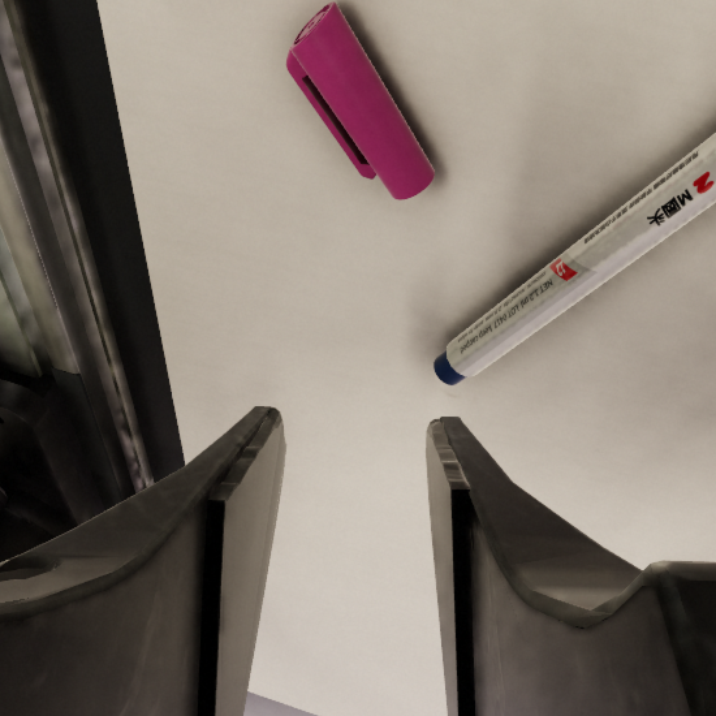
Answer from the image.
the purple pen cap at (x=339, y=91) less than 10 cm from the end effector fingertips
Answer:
Yes
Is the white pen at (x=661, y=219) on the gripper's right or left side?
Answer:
Right
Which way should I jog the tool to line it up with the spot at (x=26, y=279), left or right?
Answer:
Left
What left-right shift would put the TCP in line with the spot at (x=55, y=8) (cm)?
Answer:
Left 8.1 cm
